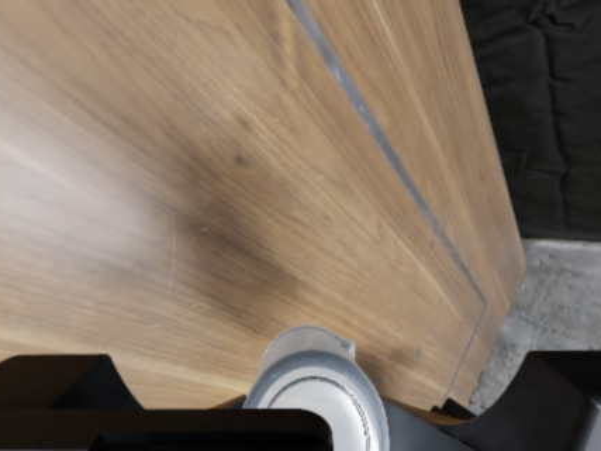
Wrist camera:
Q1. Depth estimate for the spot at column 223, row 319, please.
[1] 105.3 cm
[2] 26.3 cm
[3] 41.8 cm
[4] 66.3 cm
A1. 2

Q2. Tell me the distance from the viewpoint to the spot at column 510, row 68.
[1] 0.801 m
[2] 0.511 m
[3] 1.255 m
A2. 2

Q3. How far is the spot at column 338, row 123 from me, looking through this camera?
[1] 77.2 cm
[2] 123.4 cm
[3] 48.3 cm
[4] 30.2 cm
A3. 4

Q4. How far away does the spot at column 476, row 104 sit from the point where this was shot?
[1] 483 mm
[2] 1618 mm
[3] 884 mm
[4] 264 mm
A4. 1

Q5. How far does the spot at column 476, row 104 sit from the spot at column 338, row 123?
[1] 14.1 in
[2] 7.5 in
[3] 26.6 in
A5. 1

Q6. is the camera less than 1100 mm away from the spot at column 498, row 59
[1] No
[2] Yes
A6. 2

